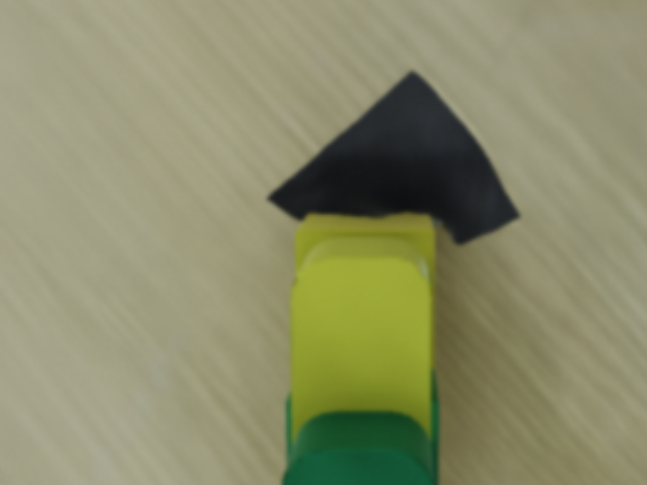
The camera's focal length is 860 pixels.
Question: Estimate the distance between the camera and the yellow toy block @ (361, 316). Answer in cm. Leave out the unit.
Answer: 17.3

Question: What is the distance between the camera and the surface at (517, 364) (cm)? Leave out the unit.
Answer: 23.3

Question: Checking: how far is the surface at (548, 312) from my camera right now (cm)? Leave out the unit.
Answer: 23.0

